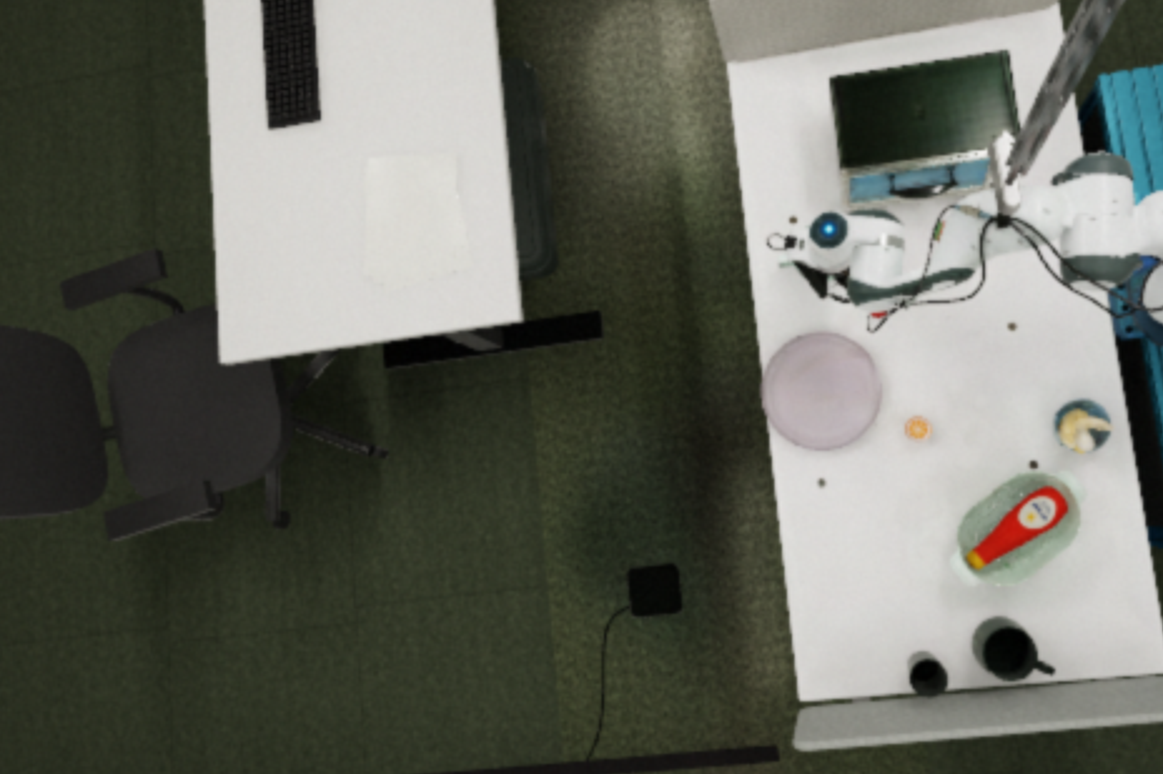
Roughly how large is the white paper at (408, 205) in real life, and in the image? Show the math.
Real span ≈ 30.1 cm
Edge pixels: (400, 155), (421, 281)
Apparent span = √((421 − 400)² + (281 − 155)²) = 128 px
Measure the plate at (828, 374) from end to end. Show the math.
Real span ≈ 26.8 cm
Edge pixels: (822, 330), (822, 450)
Apparent span = 450 − 330 = 120 px
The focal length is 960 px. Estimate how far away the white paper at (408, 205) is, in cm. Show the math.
Distance from the camera = focal length × real span ÷ apparent span = 960 × 30.1 ÷ 128 = 225.8 cm
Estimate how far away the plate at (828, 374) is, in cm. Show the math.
Distance from the camera = focal length × real span ÷ apparent span = 960 × 26.8 ÷ 120 = 214.4 cm
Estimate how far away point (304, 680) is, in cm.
285.5
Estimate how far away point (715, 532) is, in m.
2.733
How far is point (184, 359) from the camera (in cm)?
251.1
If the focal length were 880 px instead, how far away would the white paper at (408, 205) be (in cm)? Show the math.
Distance from the camera = focal length × real span ÷ apparent span = 880 × 30.1 ÷ 128 = 206.9 cm
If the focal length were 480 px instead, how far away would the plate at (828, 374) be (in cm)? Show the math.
Distance from the camera = focal length × real span ÷ apparent span = 480 × 26.8 ÷ 120 = 107.2 cm
